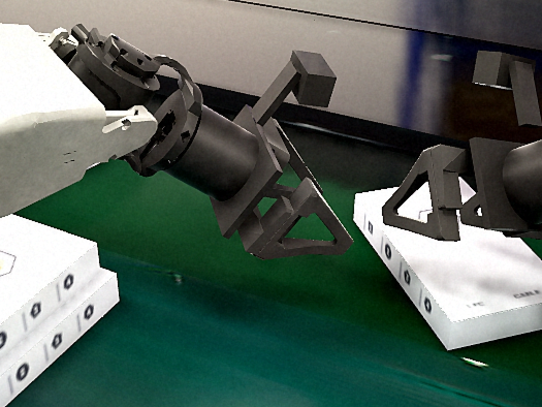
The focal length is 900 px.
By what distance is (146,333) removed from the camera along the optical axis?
71.7cm

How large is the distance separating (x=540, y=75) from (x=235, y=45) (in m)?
0.393

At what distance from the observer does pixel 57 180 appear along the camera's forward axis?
22.70 inches

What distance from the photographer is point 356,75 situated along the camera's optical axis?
1124 mm

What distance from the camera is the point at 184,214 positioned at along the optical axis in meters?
0.863

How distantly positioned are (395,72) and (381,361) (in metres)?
0.530

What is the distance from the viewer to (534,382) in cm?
67.3

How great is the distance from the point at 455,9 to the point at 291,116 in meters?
0.417

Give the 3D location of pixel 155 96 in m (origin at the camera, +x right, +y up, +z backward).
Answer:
(-0.137, 0.127, -1.072)

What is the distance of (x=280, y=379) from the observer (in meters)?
0.674

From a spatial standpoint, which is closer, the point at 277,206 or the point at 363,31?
the point at 277,206

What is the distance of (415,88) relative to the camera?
3.595 ft

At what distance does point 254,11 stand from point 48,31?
0.293 metres

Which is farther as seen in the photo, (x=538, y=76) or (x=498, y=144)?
(x=538, y=76)

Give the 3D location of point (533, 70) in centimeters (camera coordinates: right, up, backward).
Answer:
(19.7, 10.0, -67.9)

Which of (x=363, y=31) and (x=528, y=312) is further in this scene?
(x=363, y=31)

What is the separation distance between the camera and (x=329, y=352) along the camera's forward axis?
2.293ft

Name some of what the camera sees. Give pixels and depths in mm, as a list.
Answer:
- white box (31,349): 659 mm
